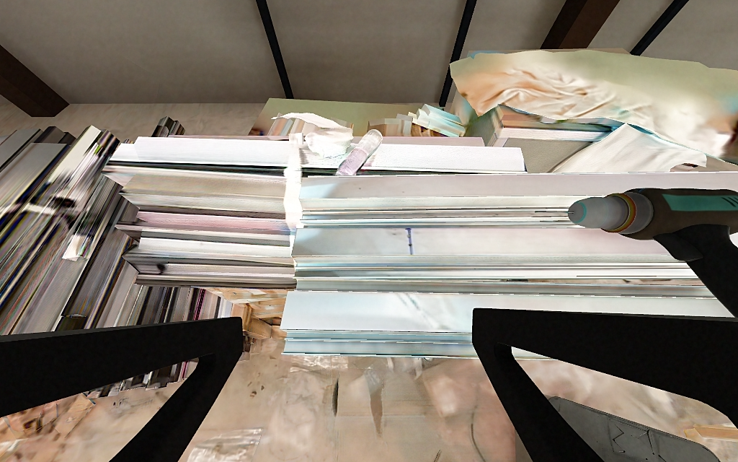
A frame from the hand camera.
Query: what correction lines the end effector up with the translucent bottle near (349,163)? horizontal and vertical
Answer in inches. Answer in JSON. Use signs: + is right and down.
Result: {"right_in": -1.4, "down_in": -6.1}
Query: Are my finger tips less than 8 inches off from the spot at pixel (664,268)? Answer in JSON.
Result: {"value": false}
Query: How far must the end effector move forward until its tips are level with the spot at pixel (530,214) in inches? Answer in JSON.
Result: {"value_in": 9.1}
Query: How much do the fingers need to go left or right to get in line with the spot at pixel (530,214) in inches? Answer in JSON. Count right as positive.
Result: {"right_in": 9.3}
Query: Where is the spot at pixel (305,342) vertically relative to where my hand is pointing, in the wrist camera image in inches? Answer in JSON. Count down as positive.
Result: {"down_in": 3.8}
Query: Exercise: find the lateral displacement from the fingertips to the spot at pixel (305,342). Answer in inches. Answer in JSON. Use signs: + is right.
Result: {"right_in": -2.6}
